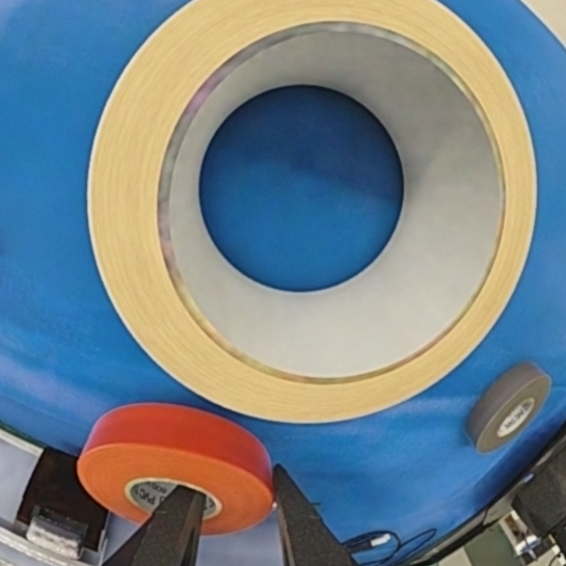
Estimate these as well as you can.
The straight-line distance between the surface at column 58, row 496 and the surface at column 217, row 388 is 13.9 cm.
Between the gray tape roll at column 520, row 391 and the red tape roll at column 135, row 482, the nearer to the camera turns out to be the red tape roll.
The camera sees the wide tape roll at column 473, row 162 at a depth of 6.6 cm.
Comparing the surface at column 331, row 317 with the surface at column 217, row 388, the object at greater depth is the surface at column 331, row 317.
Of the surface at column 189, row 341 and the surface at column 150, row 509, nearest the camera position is the surface at column 189, row 341.
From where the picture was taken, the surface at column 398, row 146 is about 9.9 cm away.
